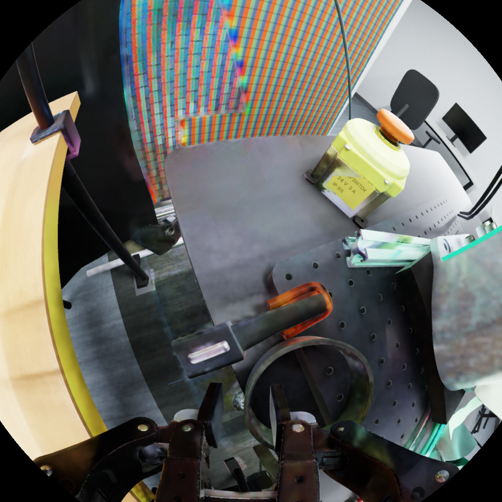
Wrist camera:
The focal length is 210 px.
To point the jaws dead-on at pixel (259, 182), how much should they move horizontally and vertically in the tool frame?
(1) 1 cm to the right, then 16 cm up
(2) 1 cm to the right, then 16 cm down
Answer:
(1) 1 cm to the right, then 16 cm up
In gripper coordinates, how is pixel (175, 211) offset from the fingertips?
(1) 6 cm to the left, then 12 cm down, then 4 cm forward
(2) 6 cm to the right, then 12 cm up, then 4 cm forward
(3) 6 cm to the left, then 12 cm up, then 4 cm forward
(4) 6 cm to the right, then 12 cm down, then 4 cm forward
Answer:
(3) 6 cm to the left, then 12 cm up, then 4 cm forward
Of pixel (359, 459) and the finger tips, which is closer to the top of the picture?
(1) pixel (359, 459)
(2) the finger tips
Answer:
(2) the finger tips
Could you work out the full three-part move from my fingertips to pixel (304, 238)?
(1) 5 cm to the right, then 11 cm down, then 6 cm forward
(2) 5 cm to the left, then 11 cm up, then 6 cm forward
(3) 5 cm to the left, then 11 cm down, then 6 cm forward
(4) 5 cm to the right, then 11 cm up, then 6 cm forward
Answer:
(4) 5 cm to the right, then 11 cm up, then 6 cm forward
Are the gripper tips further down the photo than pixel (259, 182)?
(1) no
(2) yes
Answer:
(2) yes
